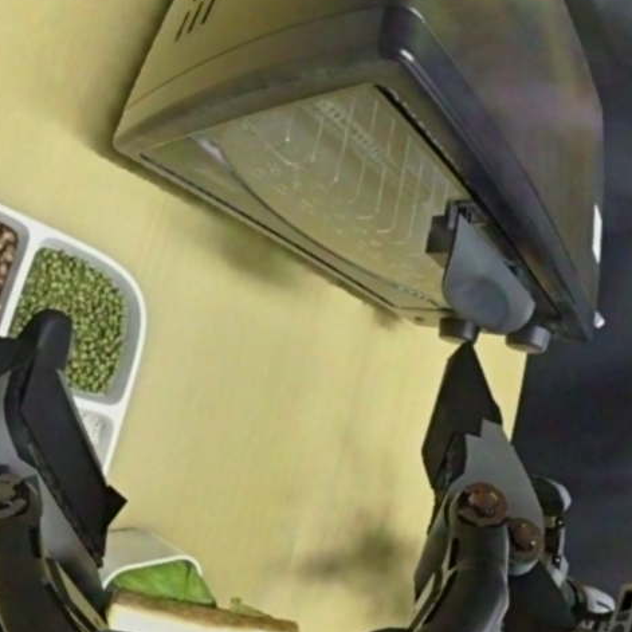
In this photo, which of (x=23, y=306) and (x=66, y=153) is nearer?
(x=23, y=306)

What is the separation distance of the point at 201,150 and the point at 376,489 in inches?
15.62

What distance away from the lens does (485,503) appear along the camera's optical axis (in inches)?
3.08

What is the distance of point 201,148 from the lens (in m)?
0.234

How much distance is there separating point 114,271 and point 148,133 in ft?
0.260

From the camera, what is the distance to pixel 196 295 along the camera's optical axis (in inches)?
12.96

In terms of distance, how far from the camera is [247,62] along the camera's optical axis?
17.5 centimetres

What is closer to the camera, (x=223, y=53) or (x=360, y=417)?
(x=223, y=53)

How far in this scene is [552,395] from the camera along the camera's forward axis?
121.9 cm

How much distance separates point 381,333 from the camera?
49.8 cm

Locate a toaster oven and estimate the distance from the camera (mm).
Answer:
(349, 24), 150 mm

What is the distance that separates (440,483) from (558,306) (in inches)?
10.36

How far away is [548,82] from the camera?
26.2 cm

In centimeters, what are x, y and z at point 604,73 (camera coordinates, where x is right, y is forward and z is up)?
(49.4, 71.6, 40.5)

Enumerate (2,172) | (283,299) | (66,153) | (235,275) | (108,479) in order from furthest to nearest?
(283,299) → (235,275) → (108,479) → (66,153) → (2,172)

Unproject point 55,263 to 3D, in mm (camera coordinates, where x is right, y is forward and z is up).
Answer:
(-133, 242, 28)

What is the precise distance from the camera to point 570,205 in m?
0.300
